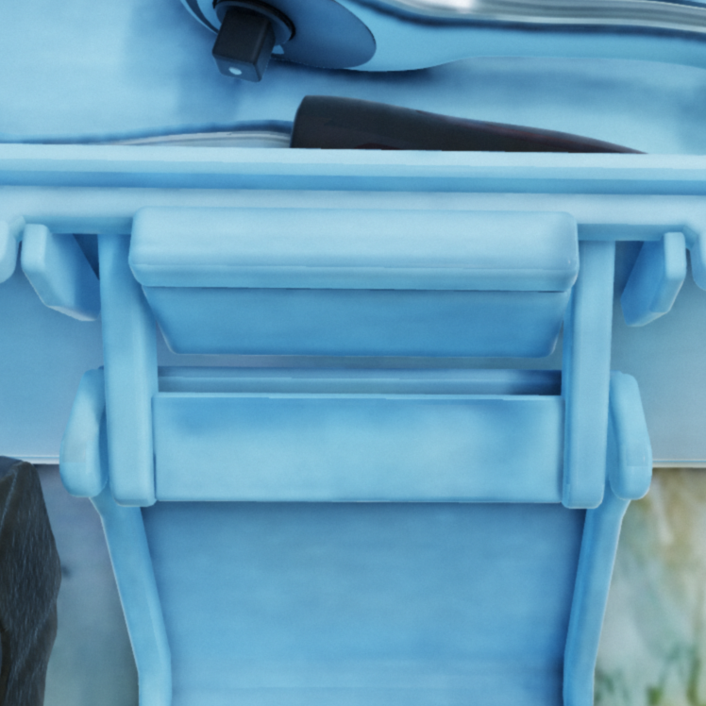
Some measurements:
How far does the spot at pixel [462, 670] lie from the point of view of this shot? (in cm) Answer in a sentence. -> The z-distance from the camera to the spot at pixel [462, 670] is 11.8 cm.
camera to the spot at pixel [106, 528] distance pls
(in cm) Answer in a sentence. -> Along the camera's viewing axis, the spot at pixel [106, 528] is 10.2 cm out.
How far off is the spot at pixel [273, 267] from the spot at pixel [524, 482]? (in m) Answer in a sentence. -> The vector from the spot at pixel [524, 482] to the spot at pixel [273, 267] has a length of 0.028 m.
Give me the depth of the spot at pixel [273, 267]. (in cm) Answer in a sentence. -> The spot at pixel [273, 267] has a depth from the camera of 8.3 cm.
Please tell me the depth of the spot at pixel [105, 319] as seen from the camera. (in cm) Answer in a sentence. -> Seen from the camera, the spot at pixel [105, 319] lies at a depth of 9.0 cm.
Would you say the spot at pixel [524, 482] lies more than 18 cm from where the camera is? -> no
